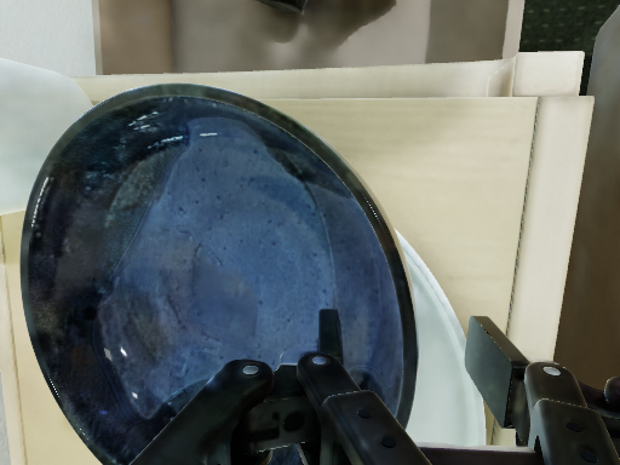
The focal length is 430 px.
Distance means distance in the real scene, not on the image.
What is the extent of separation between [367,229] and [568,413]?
3.72 inches

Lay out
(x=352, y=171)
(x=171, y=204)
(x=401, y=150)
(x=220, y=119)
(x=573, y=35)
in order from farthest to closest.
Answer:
(x=573, y=35) > (x=171, y=204) > (x=401, y=150) > (x=220, y=119) > (x=352, y=171)

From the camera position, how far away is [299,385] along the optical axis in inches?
4.57

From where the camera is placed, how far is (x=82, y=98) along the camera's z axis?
0.253 m

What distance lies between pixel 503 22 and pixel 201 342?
311 mm

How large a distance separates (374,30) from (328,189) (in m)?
0.243

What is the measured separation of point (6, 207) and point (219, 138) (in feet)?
0.424

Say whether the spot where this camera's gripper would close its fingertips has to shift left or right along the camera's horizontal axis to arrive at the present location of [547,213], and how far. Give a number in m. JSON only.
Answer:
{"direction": "right", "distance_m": 0.062}

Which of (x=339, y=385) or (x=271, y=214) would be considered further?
(x=271, y=214)

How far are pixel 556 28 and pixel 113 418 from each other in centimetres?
88.4

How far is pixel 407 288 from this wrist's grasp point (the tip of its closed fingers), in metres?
0.036

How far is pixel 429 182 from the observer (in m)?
0.197

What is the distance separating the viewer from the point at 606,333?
416 millimetres

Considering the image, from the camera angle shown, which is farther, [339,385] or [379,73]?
[379,73]

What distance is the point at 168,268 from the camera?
23.5 cm

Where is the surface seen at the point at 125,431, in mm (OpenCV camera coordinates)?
(-92, 100, 217)

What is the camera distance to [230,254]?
0.744 ft

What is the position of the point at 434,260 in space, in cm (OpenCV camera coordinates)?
(5.8, 1.3, 20.2)

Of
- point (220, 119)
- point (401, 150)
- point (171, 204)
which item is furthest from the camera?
point (171, 204)

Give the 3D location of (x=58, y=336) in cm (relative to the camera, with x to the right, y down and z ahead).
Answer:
(-12.7, 5.2, 21.9)

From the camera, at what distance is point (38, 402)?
352 mm

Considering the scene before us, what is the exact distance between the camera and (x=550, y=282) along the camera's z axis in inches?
7.14

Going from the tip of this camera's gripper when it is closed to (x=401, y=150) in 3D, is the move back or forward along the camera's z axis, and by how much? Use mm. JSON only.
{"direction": "forward", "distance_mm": 33}

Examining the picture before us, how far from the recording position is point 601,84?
1.955 feet

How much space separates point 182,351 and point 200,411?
5.92 inches

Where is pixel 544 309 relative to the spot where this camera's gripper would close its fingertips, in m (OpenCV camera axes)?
(0.064, -0.006, 0.017)

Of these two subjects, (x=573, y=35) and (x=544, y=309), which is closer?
(x=544, y=309)
